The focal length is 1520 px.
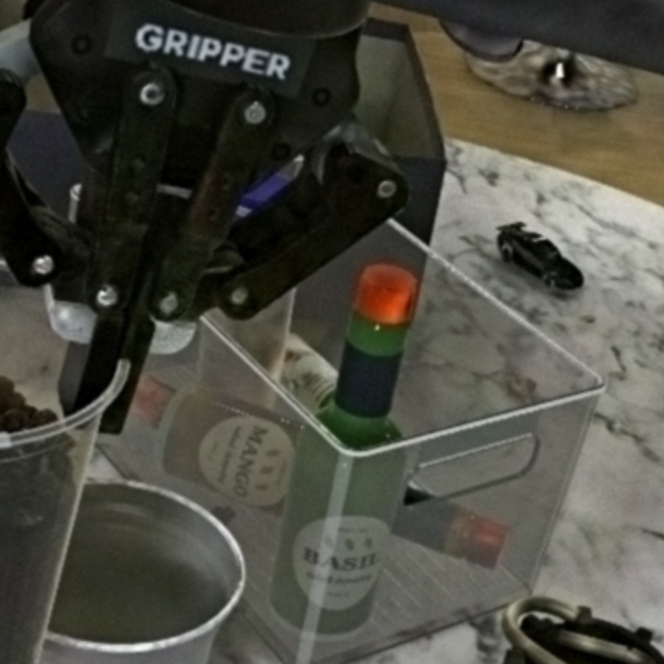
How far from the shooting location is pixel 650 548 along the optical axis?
2.666 feet

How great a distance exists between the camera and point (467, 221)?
3.725 ft

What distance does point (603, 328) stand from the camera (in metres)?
1.023

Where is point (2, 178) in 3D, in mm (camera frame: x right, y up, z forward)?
(-79, 36, 366)

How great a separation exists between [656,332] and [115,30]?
0.728 meters

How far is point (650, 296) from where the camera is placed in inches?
42.35

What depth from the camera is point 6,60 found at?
0.360 metres

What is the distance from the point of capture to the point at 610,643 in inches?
16.63

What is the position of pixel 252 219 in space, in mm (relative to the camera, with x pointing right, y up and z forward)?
(-22, 31, 417)

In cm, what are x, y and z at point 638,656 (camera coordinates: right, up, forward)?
(8.5, -9.0, 42.0)

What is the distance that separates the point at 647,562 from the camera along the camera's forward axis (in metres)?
0.801

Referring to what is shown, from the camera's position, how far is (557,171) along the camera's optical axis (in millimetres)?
1245

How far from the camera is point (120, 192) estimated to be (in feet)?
1.221

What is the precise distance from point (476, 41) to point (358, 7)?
58mm
